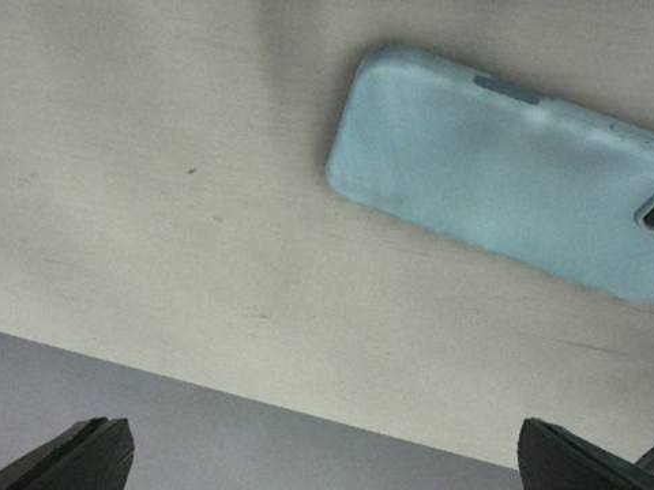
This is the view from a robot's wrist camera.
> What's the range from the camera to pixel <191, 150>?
Approximately 27.6 centimeters
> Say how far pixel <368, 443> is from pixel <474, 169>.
Approximately 40.5 centimeters
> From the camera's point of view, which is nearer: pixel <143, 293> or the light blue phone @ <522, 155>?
The light blue phone @ <522, 155>
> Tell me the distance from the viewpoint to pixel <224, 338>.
Approximately 43.7 centimeters
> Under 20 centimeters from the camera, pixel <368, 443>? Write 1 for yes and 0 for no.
0
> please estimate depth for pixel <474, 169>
Approximately 22.0 centimeters
